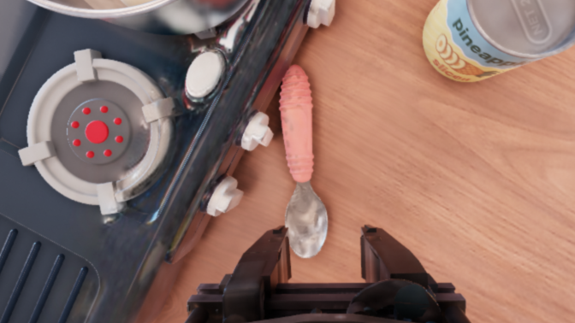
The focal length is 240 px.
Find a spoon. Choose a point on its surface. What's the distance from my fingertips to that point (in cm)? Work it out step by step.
Where the fingertips would meet: pixel (325, 248), depth: about 13.4 cm
Spoon: pixel (306, 235), depth: about 17.3 cm
Ahead = object depth - fingertip depth = 17.3 - 13.4 = 3.9 cm
Right of the fingertips: about -1.2 cm
Down from the fingertips: about 0.9 cm
Total distance = sqrt(ahead^2 + right^2 + down^2) = sqrt(3.9^2 + (-1.2)^2 + 0.9^2) = 4.2 cm
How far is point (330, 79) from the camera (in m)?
0.176
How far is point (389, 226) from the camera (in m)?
0.176
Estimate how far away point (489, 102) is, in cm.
17.3
